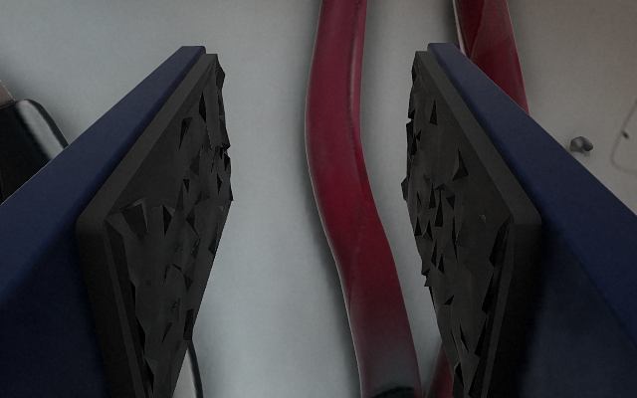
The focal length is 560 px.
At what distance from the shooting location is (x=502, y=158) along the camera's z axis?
1.94 inches

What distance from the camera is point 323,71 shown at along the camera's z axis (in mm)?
140

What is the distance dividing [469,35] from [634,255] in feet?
0.412

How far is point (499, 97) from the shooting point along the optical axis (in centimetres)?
6.1

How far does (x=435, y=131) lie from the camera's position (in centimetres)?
6.8

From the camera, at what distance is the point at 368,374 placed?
0.435 feet

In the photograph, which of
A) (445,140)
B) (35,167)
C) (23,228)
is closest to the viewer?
(23,228)

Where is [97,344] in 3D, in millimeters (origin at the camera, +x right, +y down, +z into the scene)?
(-17, 11, 44)

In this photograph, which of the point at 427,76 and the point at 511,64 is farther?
the point at 511,64

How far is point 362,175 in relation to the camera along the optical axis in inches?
5.42

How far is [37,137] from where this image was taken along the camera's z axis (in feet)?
0.423

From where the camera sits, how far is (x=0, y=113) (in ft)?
0.421

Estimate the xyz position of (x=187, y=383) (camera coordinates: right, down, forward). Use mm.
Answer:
(-29, 41, 125)

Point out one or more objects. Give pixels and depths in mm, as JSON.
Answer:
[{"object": "red handled pliers", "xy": [341, 72], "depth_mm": 140}]

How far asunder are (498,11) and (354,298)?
0.083 meters

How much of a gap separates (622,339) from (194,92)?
54 millimetres

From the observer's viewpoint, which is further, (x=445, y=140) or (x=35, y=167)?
(x=35, y=167)
